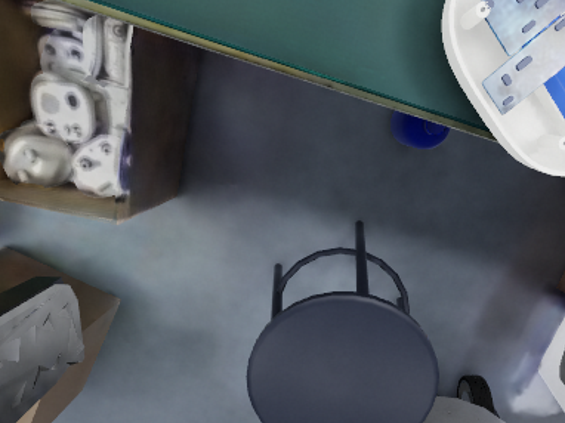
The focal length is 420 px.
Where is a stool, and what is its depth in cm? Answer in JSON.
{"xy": [312, 364], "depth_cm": 63.2}
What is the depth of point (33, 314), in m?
0.062
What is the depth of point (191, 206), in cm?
98.4
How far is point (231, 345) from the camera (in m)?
1.108
